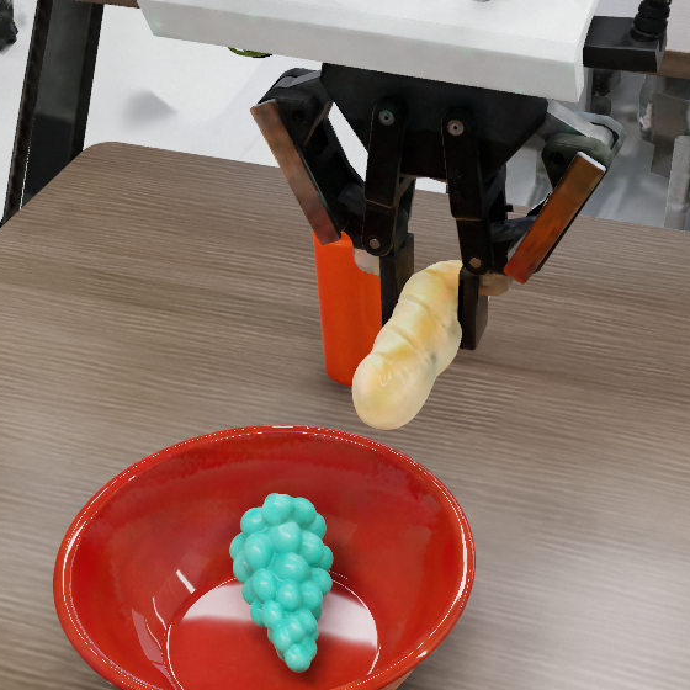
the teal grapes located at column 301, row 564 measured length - 7 centimetres
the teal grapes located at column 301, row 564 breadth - 4 centimetres
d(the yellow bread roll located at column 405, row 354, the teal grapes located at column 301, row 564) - 10 centimetres
